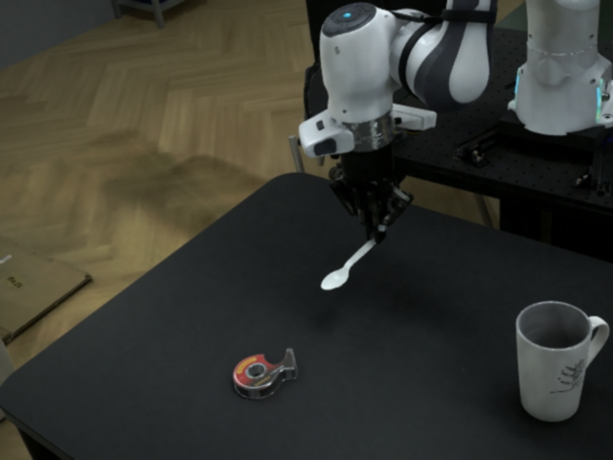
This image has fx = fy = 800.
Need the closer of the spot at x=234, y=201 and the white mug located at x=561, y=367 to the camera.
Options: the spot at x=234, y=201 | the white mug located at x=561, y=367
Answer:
the white mug located at x=561, y=367
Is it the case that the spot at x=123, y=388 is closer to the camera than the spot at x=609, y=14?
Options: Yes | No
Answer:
Yes
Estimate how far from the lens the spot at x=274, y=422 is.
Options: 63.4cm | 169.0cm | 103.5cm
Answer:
103.5cm
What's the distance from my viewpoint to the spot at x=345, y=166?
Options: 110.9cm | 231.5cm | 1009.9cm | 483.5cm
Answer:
110.9cm
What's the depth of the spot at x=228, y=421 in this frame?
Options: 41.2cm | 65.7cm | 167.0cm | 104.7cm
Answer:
104.7cm
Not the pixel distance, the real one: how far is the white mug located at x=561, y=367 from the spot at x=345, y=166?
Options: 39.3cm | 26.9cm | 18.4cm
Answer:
39.3cm
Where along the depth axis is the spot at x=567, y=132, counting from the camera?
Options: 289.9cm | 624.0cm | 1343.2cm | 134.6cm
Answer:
134.6cm
